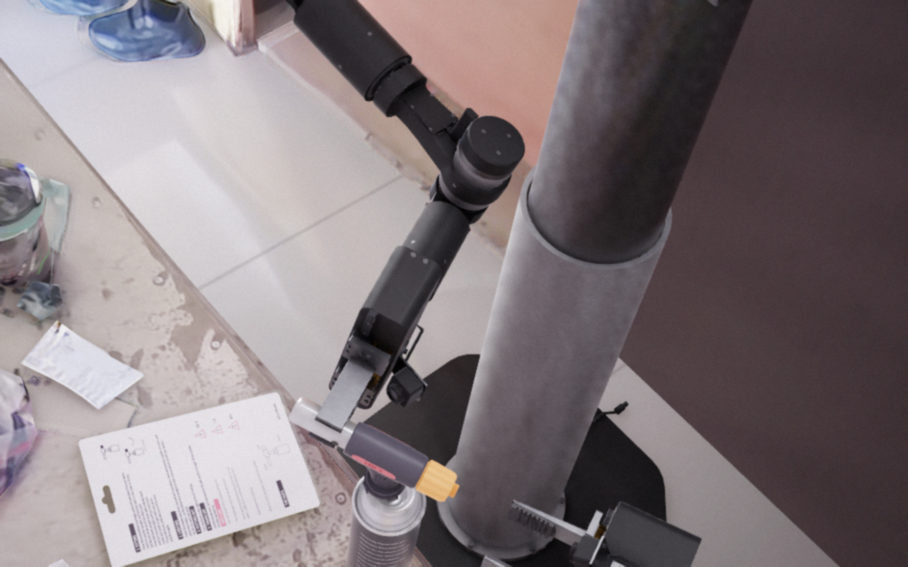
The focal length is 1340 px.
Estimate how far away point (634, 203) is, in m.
1.423
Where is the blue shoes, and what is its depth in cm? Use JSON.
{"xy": [165, 27], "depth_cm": 268.8}
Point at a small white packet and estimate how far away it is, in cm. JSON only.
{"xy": [97, 370], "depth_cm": 137.0}
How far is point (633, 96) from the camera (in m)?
1.288
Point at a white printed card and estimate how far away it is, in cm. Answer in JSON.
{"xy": [171, 500], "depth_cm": 129.3}
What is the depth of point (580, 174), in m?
1.406
